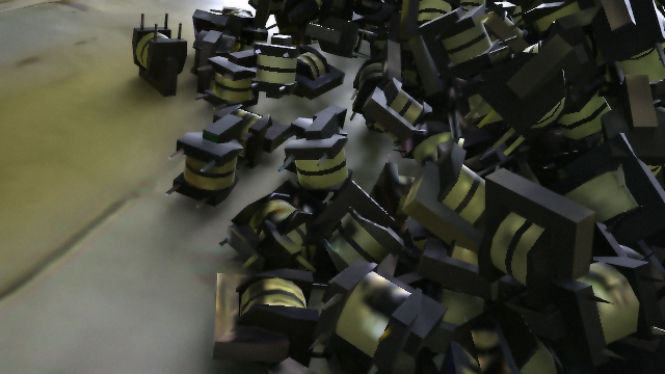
Which one's further back, the spot at pixel 216,107 or the spot at pixel 420,294?
spot at pixel 216,107

Which one's further back, the spot at pixel 306,142 or the spot at pixel 481,277?
spot at pixel 306,142

Which one's further back, the spot at pixel 554,235 or the coil at 215,144?
coil at 215,144

